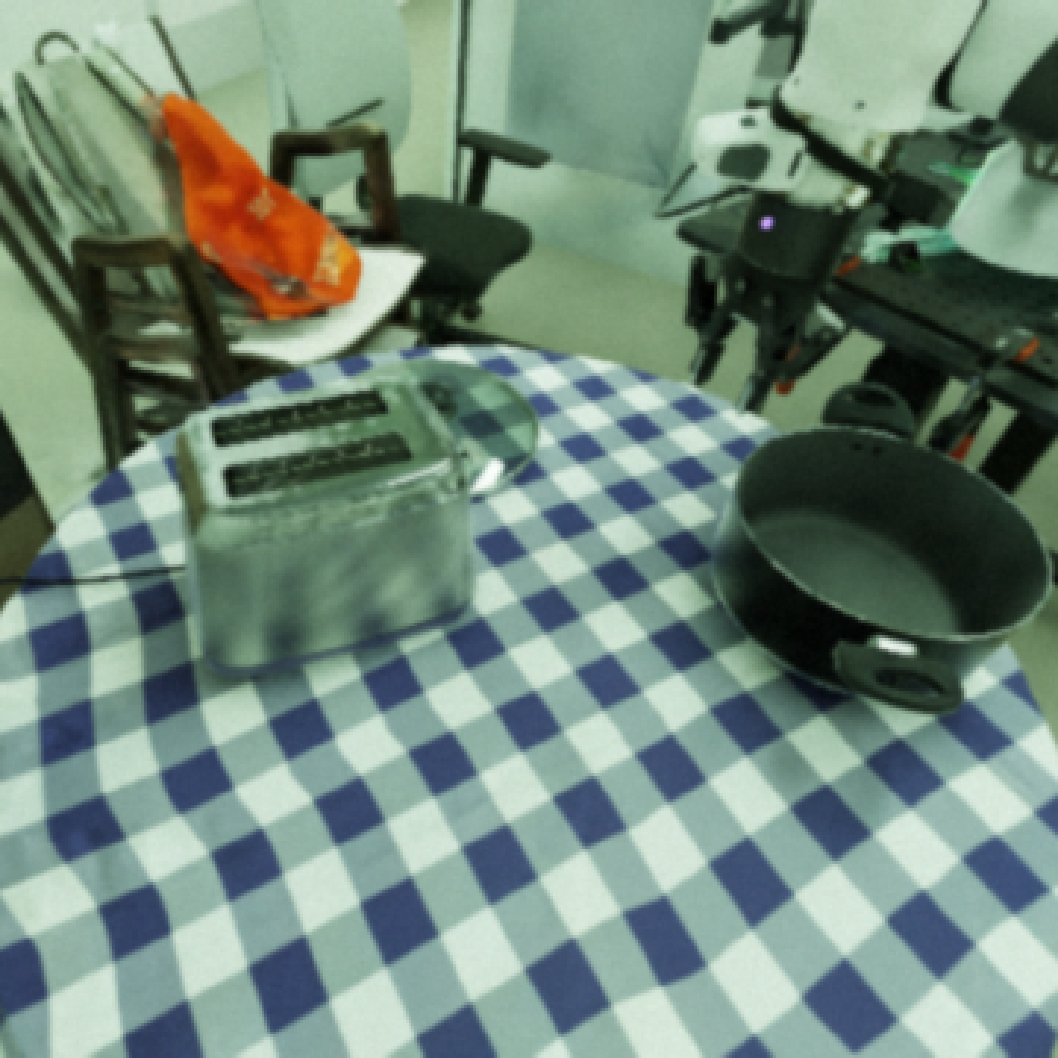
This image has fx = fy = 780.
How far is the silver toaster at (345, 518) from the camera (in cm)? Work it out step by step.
Actual size ≈ 21.2 cm
Endpoints: (185, 551), (470, 494)
Apparent size = √((470 − 185)² + (551 − 494)²) = 291 px
Distance = focal length × actual size ÷ apparent size = 780 × 21.2 ÷ 291 = 56.8 cm
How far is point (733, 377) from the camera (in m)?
2.26
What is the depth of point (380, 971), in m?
0.51
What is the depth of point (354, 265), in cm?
138.9
